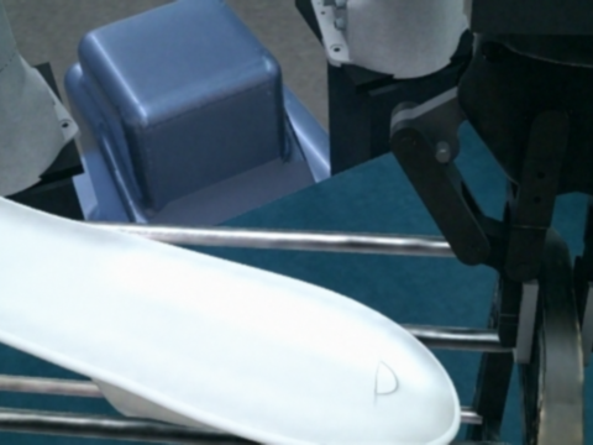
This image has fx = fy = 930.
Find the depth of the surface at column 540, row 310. ~34.7 cm
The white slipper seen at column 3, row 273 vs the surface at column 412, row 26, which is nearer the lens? the white slipper seen at column 3, row 273
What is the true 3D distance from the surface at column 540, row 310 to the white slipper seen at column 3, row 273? ~20.9 cm
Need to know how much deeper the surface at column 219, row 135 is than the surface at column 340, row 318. ~72.1 cm
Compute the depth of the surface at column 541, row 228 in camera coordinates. ~32.3 cm
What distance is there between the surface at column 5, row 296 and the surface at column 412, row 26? ~79.6 cm
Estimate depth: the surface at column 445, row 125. ~32.0 cm
